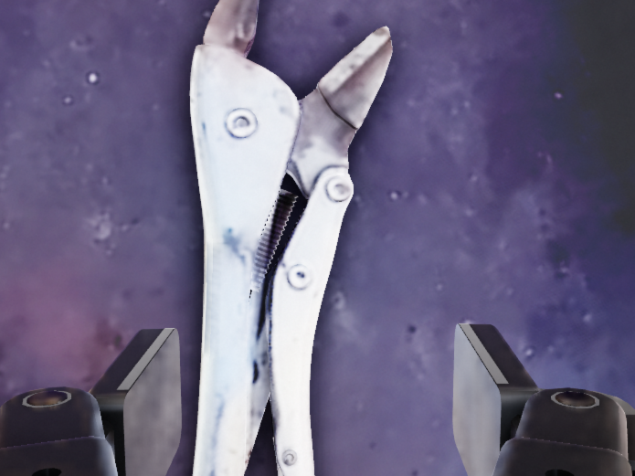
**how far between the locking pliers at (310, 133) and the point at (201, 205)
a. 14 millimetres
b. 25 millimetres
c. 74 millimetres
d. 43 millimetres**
d. 43 millimetres

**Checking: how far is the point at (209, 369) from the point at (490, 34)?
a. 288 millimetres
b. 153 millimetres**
b. 153 millimetres

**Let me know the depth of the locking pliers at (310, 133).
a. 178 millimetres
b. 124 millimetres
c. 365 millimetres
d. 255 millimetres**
d. 255 millimetres

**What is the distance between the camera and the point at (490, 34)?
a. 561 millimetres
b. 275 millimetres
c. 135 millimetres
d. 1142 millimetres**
b. 275 millimetres

